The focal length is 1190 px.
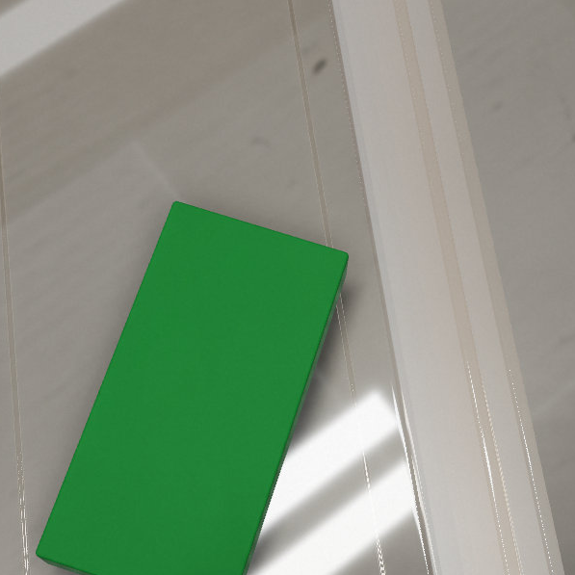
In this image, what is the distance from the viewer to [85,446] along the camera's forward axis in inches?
7.49

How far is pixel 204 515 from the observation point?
0.186 meters

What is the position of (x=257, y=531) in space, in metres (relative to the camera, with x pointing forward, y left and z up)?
(0.187, 0.005, -0.039)

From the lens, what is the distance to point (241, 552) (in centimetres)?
18.4

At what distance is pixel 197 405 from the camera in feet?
0.632

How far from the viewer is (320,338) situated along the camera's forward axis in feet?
0.646

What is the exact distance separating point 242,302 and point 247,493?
1.27 inches

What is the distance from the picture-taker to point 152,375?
194mm

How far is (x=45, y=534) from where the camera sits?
185 mm

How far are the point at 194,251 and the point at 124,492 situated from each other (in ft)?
0.139

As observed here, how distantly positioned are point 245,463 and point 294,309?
1.08 inches

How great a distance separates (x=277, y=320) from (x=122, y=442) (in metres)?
0.032

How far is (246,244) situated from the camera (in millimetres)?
203

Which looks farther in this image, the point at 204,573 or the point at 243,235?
the point at 243,235

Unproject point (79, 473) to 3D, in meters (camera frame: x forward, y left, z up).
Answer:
(0.189, 0.033, -0.030)
